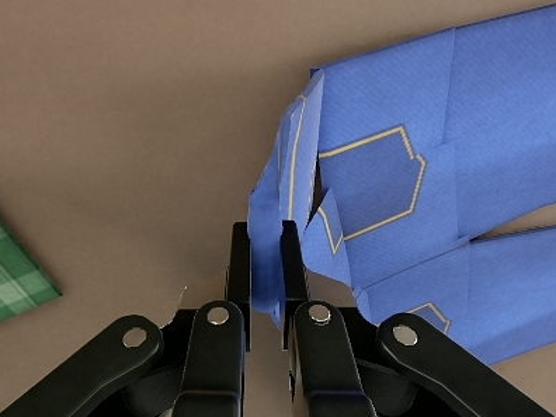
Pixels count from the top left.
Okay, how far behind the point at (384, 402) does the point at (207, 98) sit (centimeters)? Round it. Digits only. 10
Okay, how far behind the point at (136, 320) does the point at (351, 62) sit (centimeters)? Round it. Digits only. 10
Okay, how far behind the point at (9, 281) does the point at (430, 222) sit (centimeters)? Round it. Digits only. 5
